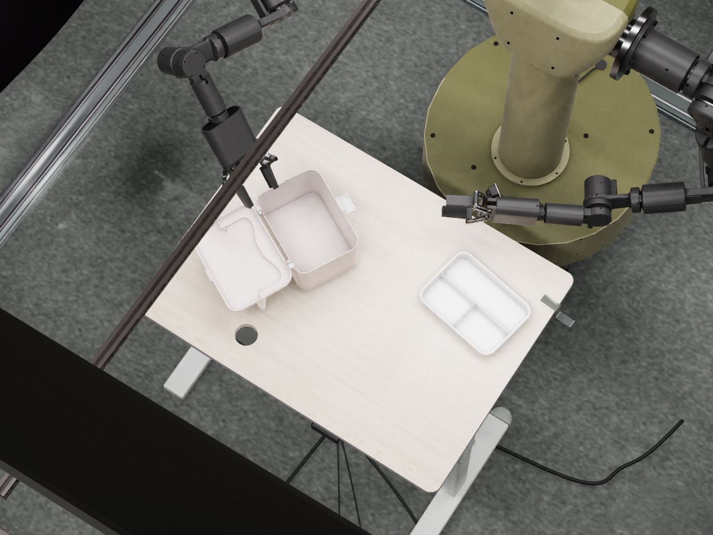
Comparing the spot at pixel <170, 317> and the spot at pixel <74, 210>, the smaller distance from the camera belongs to the spot at pixel <170, 317>.
The camera's distance to the white divided container at <490, 326> comes out to 4.43 m.
Relative to the camera, the spot at pixel <376, 259> sits at a depth of 4.49 m.
Between the spot at pixel <518, 529> and the spot at pixel <633, 19>, the one that lies farther from the camera is the spot at pixel <518, 529>.
The estimated depth of the spot at pixel <377, 412> from the camera is 4.37 m.
The camera's distance to the spot at pixel <486, 426> comes out to 4.97 m.
